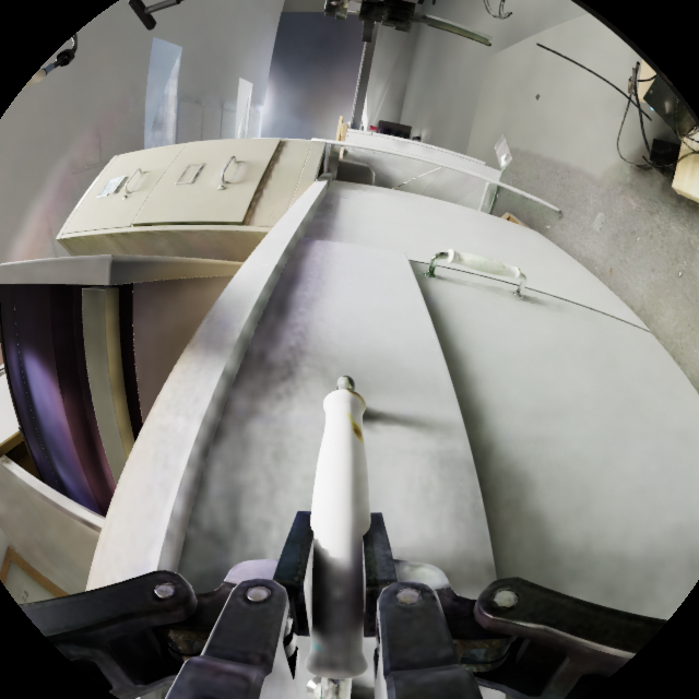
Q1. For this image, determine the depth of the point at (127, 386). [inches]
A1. 6.7

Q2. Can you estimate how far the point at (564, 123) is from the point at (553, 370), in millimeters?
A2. 1243

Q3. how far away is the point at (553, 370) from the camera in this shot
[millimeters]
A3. 216

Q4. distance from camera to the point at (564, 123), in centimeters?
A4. 67.4

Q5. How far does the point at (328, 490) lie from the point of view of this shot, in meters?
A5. 0.078

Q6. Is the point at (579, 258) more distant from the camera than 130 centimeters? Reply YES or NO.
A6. NO

